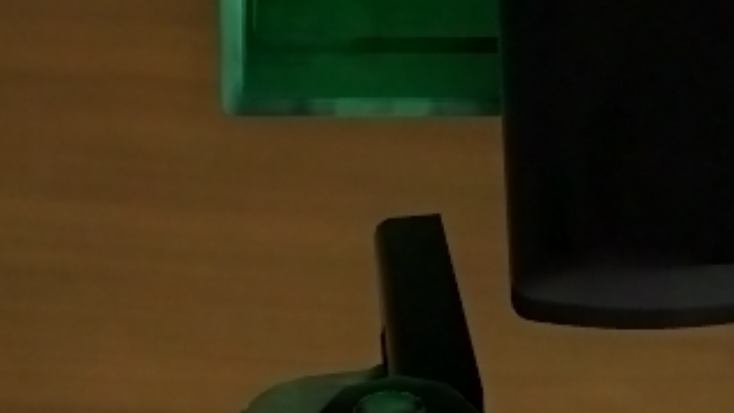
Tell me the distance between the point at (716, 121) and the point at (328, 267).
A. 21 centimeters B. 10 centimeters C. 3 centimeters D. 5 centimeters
B.
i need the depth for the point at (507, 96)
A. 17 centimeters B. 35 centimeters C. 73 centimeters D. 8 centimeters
A.
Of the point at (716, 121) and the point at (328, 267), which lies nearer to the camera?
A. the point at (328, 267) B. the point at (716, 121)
B.
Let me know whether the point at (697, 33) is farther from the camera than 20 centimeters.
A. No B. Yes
A.
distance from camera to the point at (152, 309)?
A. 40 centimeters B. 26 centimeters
B.
